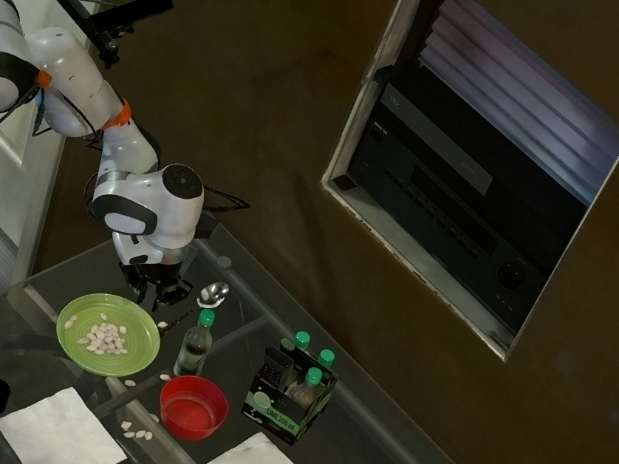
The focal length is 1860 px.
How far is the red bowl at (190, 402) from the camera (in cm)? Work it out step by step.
Physical size ≈ 12.2 cm
Edge pixels: (160, 407), (228, 407)
Apparent size = 228 − 160 = 68 px
Depth = focal length × physical size ÷ apparent size = 1860 × 12.2 ÷ 68 = 333.7 cm
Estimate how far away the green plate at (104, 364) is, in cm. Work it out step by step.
Physical size ≈ 18.7 cm
Edge pixels: (57, 318), (157, 352)
Apparent size = √((157 − 57)² + (352 − 318)²) = 106 px
Depth = focal length × physical size ÷ apparent size = 1860 × 18.7 ÷ 106 = 328.1 cm
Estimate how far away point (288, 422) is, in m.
3.230
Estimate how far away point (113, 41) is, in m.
3.211
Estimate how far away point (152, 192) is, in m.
3.006
